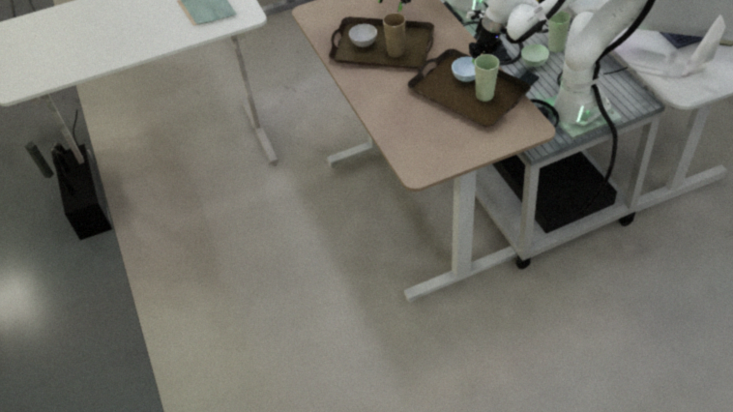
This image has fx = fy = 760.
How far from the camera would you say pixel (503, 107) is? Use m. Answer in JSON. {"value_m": 2.79}
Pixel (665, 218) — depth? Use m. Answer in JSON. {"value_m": 3.53}
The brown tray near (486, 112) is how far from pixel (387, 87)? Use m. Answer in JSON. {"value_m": 0.40}
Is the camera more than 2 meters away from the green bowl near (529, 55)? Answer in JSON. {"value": true}
